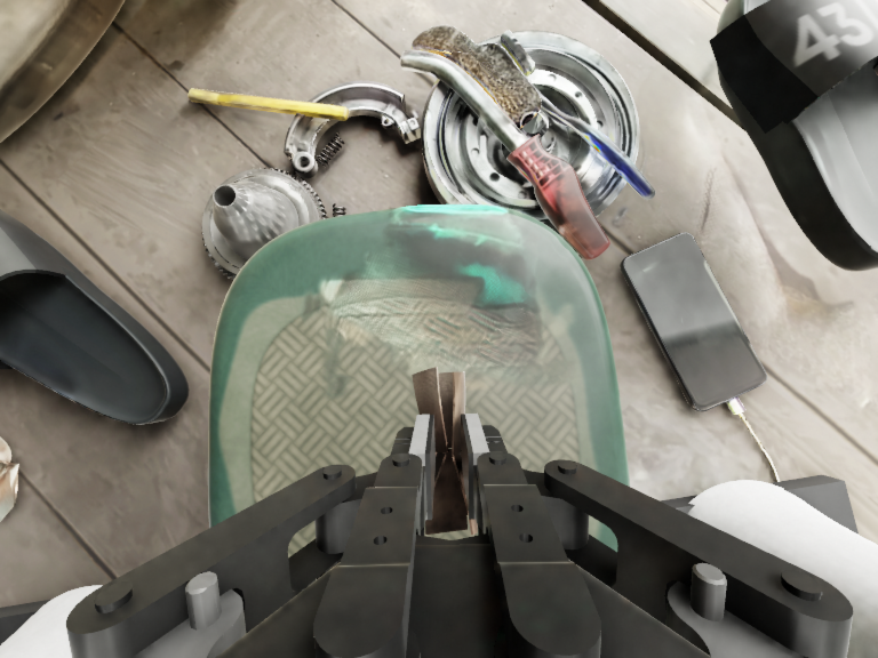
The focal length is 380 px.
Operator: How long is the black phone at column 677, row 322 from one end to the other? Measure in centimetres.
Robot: 14.9 centimeters.
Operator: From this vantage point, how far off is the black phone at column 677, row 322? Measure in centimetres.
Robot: 33.6 centimeters.
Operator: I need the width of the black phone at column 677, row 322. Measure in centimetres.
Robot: 7.3 centimeters.
